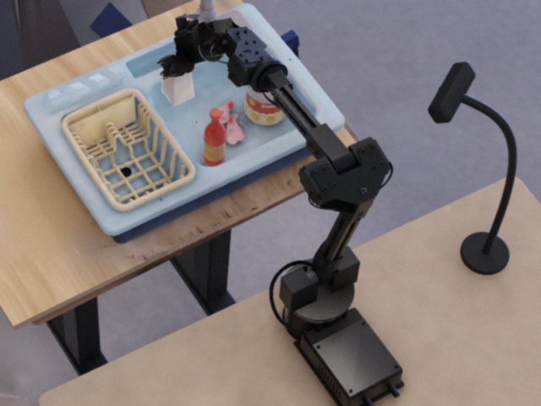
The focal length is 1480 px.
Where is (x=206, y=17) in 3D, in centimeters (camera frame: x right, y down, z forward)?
(-9.4, -27.2, 216.9)

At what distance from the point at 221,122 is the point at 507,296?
48.6 centimetres

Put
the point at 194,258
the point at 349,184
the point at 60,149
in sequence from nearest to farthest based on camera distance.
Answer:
the point at 349,184 < the point at 60,149 < the point at 194,258

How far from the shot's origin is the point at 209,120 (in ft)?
7.217

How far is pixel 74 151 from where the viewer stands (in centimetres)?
208.2

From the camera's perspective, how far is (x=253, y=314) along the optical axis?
207.9 cm

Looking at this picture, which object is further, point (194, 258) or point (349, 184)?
point (194, 258)

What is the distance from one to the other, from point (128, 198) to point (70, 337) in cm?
63.6

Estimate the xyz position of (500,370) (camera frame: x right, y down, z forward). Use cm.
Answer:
(31.8, 23.2, 205.3)

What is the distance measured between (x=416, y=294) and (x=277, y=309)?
0.201 meters

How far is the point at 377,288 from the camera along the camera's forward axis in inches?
83.36

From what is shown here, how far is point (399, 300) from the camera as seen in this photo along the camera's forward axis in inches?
82.97

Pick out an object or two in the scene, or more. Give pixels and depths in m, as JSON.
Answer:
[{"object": "can", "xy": [254, 113], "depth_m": 2.186}, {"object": "yellow dish rack", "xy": [88, 123], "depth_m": 2.114}, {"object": "pink toy", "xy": [233, 133], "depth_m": 2.166}, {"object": "red bottle", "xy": [213, 133], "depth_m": 2.088}]

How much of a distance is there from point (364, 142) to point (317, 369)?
386 mm

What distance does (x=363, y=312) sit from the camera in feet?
6.865

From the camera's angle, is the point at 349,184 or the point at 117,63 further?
the point at 117,63

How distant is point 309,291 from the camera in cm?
197.8

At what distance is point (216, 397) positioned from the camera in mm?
2001
